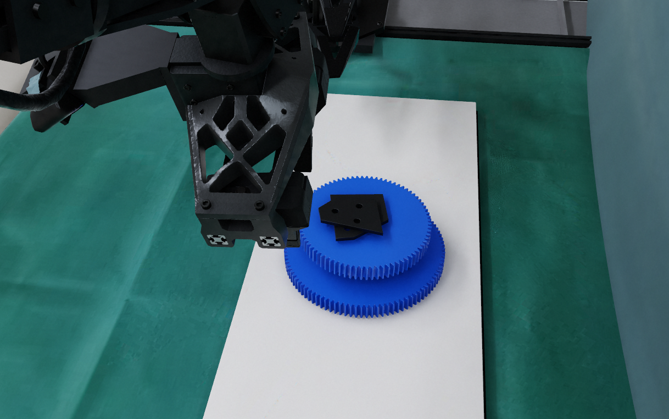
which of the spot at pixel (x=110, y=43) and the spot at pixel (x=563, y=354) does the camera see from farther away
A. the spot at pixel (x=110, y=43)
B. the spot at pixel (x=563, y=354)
B. the spot at pixel (x=563, y=354)
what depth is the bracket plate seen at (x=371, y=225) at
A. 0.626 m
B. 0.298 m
A. 0.626 m
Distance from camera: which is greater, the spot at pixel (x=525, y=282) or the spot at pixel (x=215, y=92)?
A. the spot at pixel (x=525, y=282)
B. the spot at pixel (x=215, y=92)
A. the spot at pixel (x=525, y=282)
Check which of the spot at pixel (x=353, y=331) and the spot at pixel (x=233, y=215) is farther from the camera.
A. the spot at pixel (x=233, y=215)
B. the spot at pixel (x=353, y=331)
B. the spot at pixel (x=353, y=331)
